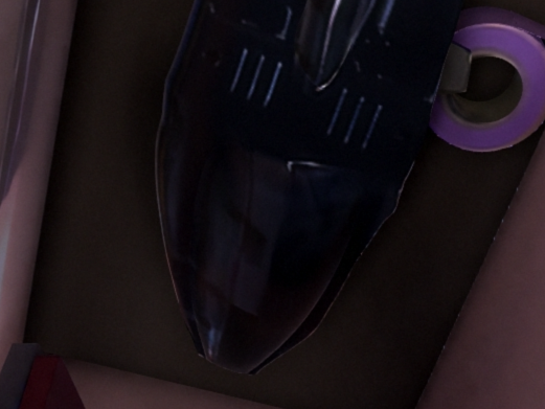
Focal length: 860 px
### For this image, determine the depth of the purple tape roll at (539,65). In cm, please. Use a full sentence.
From the lens, the purple tape roll at (539,65) is about 25.8 cm away.

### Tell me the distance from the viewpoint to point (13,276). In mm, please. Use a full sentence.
The camera is separated from point (13,276) by 310 mm.

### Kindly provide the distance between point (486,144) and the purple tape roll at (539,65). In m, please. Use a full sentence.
The Euclidean distance from point (486,144) to the purple tape roll at (539,65) measures 0.031 m.

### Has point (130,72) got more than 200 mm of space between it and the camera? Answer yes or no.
yes

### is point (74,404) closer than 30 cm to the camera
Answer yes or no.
yes

